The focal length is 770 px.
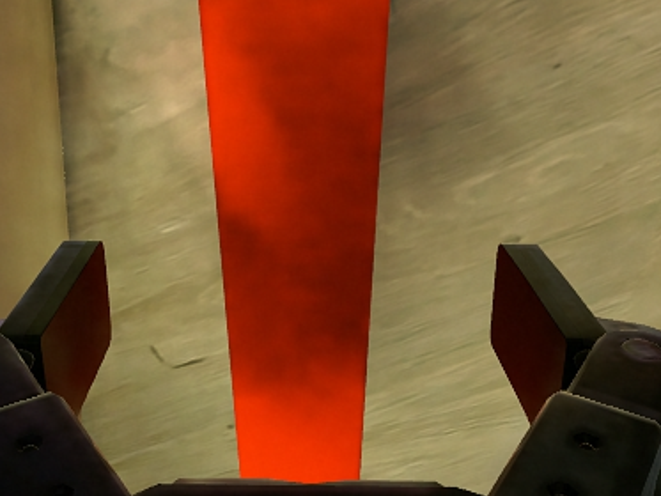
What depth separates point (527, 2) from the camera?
0.405 metres

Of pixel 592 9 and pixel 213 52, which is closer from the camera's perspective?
pixel 213 52

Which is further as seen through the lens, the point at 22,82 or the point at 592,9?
the point at 592,9

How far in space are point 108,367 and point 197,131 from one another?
0.200 metres

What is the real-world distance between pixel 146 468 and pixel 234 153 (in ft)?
1.519

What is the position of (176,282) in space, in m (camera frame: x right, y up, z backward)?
(-0.101, -0.023, -0.501)

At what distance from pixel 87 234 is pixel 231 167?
29.8 centimetres

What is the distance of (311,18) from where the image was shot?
0.597 ft

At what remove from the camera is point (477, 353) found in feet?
1.796

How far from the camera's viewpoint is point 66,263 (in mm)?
131

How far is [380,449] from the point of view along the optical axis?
1.972 ft

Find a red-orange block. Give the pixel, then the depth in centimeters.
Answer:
[314, 213], 21.8 centimeters

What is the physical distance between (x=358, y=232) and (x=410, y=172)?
0.803 feet

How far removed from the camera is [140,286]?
50.2 centimetres

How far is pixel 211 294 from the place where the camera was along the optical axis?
508mm

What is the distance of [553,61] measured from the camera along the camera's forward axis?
424 millimetres

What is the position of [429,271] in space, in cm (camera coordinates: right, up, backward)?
(6.4, -1.5, -50.4)

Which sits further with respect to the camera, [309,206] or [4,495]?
[309,206]
